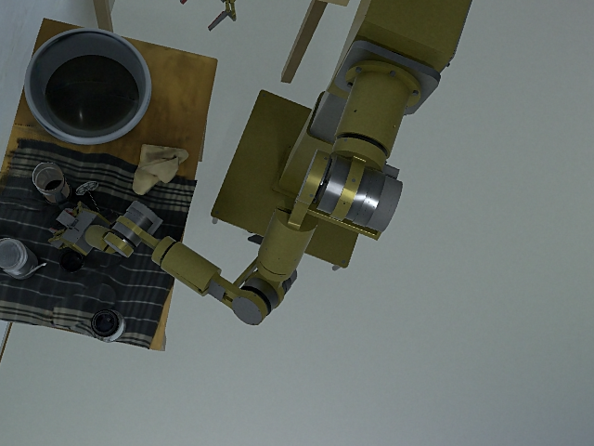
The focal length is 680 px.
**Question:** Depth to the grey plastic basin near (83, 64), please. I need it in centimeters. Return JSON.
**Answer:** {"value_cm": 182}

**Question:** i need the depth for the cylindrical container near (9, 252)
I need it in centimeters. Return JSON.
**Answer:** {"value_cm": 159}

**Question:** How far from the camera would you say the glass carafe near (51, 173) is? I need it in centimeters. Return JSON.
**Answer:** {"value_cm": 171}

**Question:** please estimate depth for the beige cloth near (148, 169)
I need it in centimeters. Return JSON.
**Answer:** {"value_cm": 180}

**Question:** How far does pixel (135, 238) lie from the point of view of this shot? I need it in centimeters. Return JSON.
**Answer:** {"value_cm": 138}

